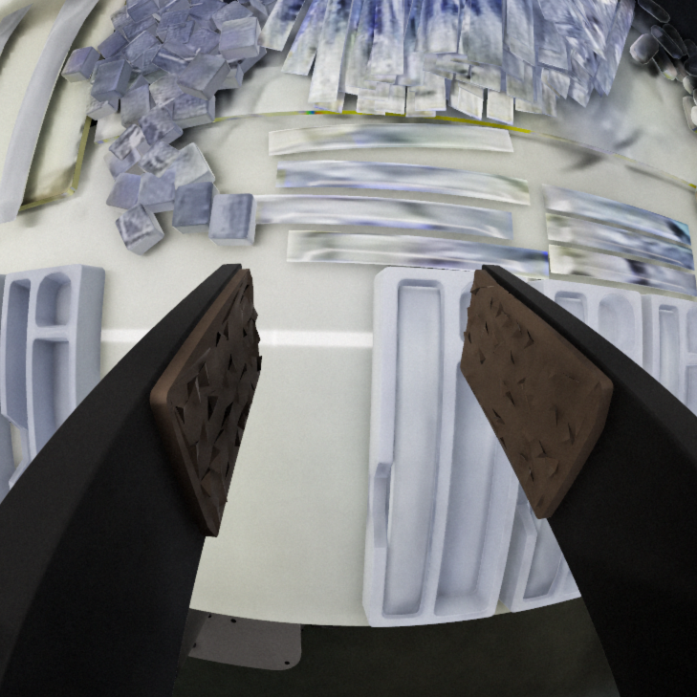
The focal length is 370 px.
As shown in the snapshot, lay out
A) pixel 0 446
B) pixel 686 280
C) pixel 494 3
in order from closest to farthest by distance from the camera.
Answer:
pixel 494 3, pixel 0 446, pixel 686 280

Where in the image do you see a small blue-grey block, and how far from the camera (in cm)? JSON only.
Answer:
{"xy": [130, 163], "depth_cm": 22.0}

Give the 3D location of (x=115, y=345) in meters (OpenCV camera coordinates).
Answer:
(-0.168, -0.003, 0.233)

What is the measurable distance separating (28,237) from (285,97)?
25.1 centimetres

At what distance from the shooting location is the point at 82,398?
213mm

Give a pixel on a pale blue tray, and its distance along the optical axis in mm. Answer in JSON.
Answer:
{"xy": [480, 508], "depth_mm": 233}

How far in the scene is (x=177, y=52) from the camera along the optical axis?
199 millimetres

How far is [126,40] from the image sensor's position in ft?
0.669

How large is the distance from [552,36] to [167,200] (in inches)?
11.49

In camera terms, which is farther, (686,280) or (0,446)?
(686,280)

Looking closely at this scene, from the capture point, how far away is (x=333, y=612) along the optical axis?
0.230 metres

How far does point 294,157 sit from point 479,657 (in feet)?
4.943

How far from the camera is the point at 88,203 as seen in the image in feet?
0.773

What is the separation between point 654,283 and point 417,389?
0.233 m

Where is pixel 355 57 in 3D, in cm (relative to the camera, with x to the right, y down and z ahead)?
(0.5, -20.2, 20.6)

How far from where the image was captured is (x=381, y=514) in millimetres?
227

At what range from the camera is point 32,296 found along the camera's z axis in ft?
0.678

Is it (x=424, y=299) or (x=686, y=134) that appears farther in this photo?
(x=686, y=134)

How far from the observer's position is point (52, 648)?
1.3 cm
